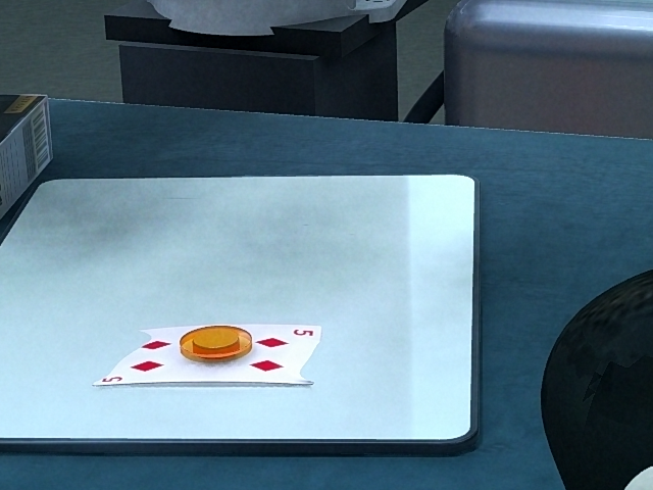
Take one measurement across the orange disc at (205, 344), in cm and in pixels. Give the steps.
True size ≈ 2.9 cm
Edge pixels: (179, 344), (252, 344)
Size in the image = 252 − 179 = 73 px
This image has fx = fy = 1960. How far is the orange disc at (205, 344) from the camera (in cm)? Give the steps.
Depth = focal length × true size / size in the image = 1960 × 2.9 / 73 = 77.9 cm
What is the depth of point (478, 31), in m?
1.224
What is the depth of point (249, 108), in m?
1.259
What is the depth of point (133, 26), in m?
1.287
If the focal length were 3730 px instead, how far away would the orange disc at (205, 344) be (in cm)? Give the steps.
Depth = focal length × true size / size in the image = 3730 × 2.9 / 73 = 148.2 cm
